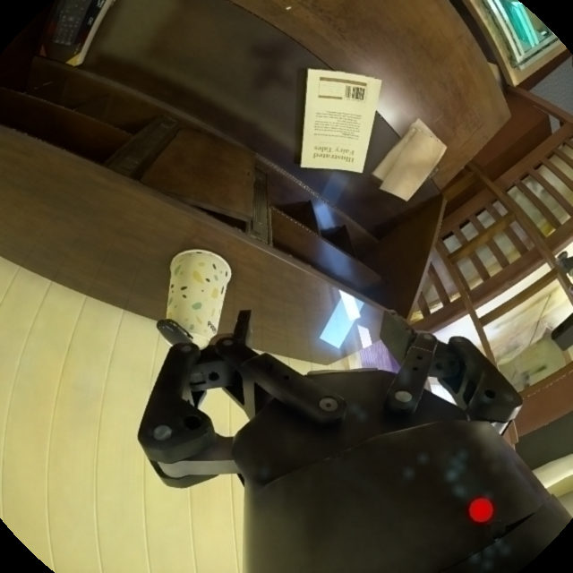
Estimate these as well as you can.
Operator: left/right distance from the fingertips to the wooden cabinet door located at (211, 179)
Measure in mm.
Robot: Left by 115 mm.
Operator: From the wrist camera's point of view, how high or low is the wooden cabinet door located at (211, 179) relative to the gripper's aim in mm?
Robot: Up by 112 mm.
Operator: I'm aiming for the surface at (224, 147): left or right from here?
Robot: Left.
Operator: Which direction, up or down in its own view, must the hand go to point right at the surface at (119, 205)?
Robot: Up.
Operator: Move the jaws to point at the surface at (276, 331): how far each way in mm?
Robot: Left by 27 mm; down by 170 mm.
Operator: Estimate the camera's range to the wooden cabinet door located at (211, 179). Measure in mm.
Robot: Roughly 320 mm.
